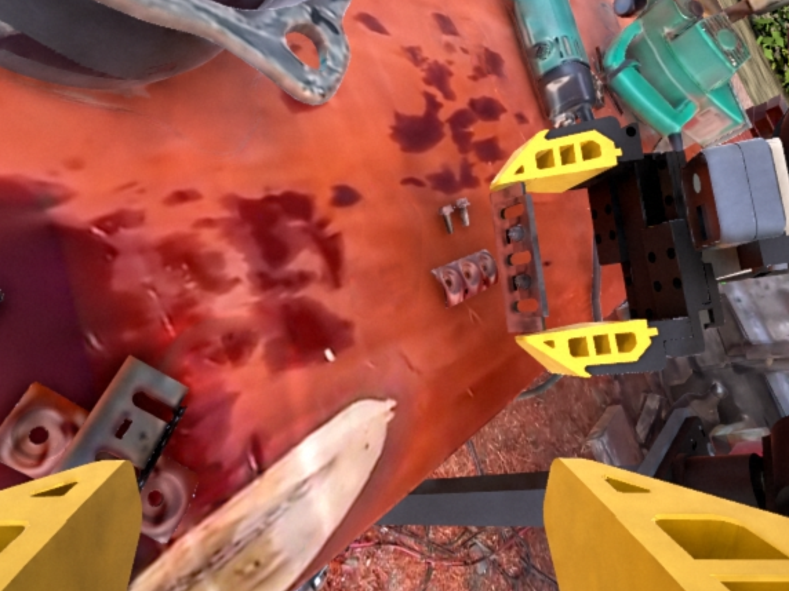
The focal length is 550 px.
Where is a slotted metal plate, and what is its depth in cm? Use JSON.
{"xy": [506, 230], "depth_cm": 30.9}
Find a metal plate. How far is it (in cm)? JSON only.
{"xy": [65, 416], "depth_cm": 21.2}
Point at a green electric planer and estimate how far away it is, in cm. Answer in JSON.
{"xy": [650, 64], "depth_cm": 79.9}
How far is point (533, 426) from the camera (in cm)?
178.7
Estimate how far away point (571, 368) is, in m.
0.290
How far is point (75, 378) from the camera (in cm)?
22.3
